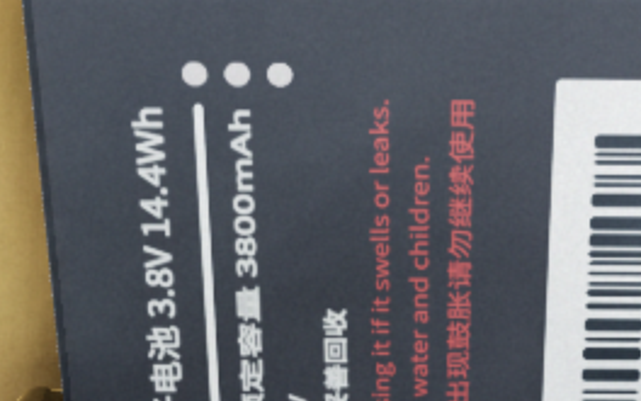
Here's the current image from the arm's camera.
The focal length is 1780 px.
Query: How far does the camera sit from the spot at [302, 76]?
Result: 10.1 centimetres.
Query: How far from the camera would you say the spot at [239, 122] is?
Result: 10.2 centimetres.
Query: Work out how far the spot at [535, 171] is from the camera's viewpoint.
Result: 10.2 centimetres.
